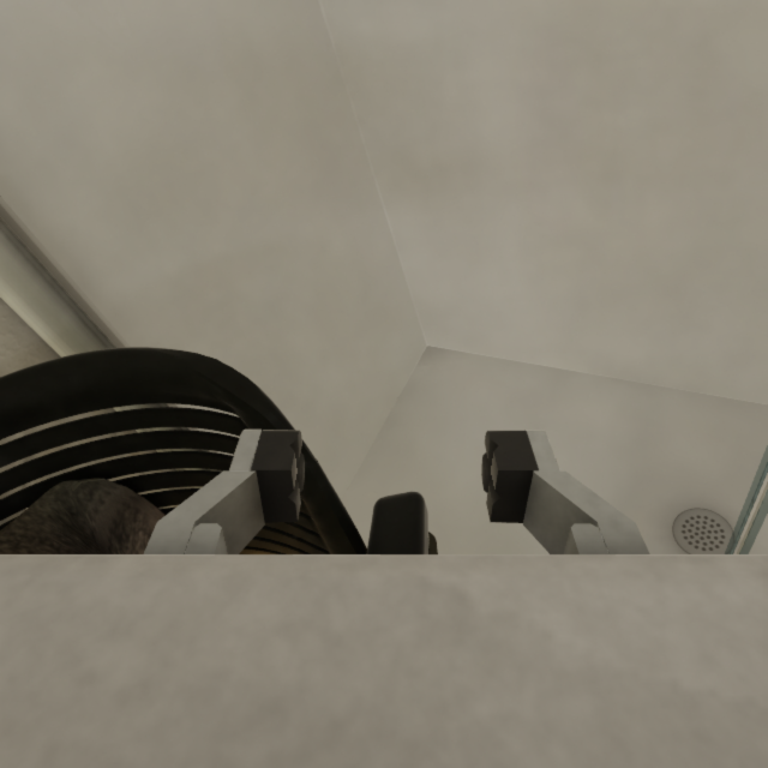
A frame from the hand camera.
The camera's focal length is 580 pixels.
Please identify which of the surface at [409, 547] and the surface at [100, 379] is closest to the gripper fingertips.
The surface at [409, 547]
gap between jaw tips and the surface at [259, 399] in inches?
12.5 inches
